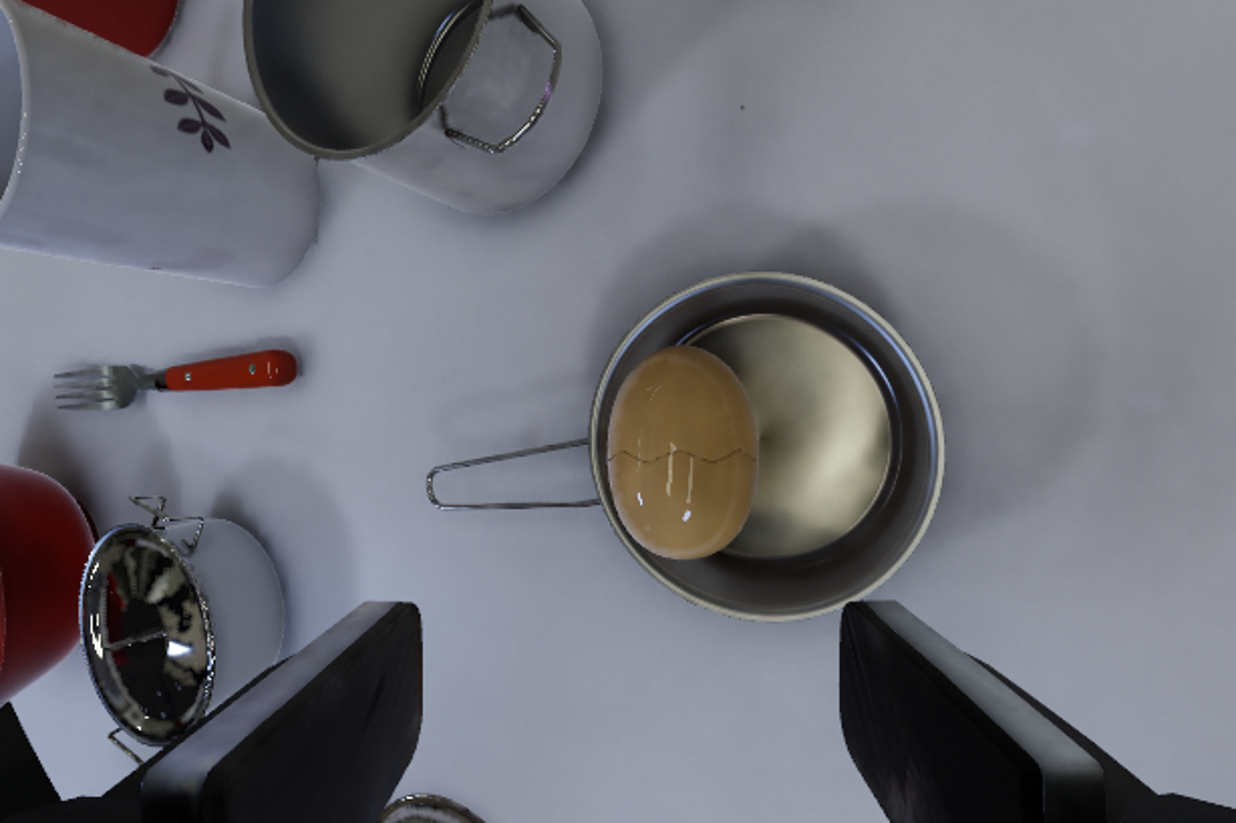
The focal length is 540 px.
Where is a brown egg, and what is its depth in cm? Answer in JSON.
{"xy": [709, 415], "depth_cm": 14.3}
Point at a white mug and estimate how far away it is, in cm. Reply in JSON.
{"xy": [5, 143], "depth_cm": 21.1}
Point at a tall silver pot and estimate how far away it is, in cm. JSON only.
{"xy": [429, 55], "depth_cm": 22.3}
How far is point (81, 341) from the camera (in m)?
0.33
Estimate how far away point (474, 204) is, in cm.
19.8
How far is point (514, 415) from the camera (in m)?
0.21
